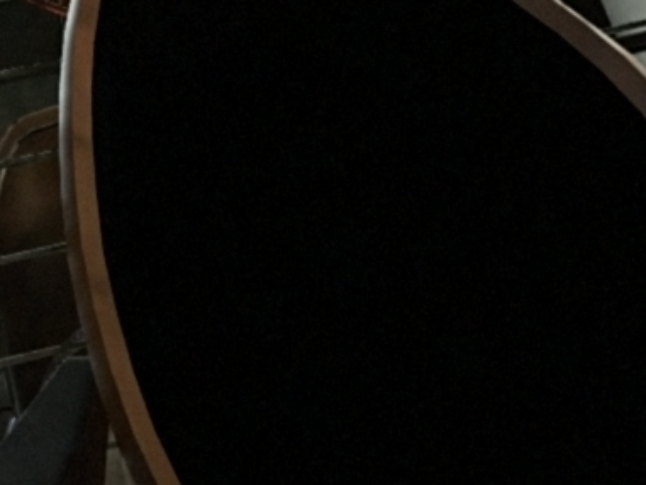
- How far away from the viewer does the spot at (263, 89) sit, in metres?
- 0.266 m.
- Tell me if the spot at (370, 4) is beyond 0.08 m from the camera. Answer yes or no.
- Yes.
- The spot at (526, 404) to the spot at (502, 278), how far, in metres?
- 0.036 m.
